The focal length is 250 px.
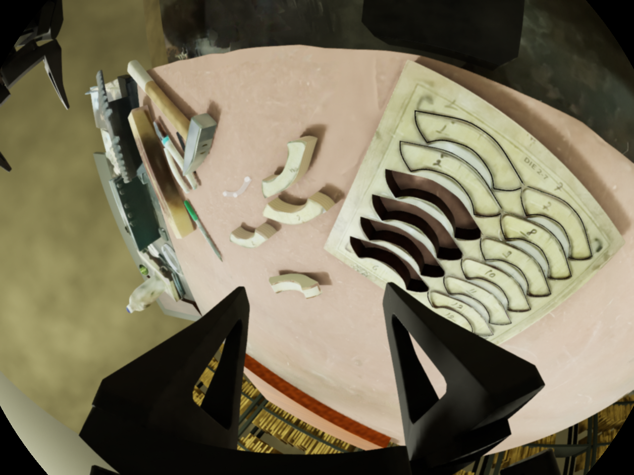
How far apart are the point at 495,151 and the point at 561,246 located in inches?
4.03

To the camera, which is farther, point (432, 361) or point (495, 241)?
point (495, 241)

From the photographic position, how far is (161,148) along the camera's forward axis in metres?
0.404

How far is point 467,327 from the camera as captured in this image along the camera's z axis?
0.226m

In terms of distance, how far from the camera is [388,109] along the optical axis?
0.540ft

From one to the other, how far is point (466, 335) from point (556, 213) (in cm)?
16.2

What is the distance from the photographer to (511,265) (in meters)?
0.168

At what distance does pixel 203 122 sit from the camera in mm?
278

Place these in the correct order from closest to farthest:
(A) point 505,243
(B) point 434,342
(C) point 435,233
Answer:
(B) point 434,342
(A) point 505,243
(C) point 435,233

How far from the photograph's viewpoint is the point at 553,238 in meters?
0.135

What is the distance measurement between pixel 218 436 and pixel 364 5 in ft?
3.807

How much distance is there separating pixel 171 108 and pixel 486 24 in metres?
0.984

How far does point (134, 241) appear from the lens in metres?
0.652

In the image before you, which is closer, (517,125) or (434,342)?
(434,342)

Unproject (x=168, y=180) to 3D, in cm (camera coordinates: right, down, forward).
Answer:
(-29.8, -11.5, 42.6)

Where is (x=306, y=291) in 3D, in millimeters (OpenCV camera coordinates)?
(-14, 73, 331)

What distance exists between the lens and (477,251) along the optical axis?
18.2 cm
